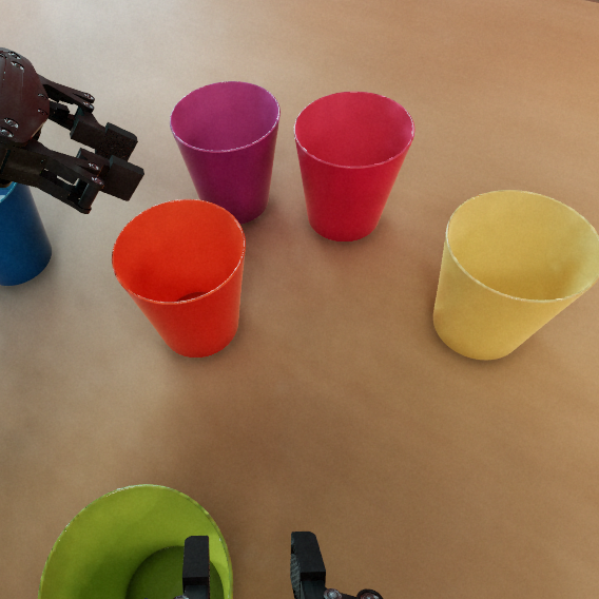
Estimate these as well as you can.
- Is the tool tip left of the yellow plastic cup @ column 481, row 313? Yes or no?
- Yes.
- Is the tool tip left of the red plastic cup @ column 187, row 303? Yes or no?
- No.
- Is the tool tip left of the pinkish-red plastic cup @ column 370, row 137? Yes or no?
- Yes.
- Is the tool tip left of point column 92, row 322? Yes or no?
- No.
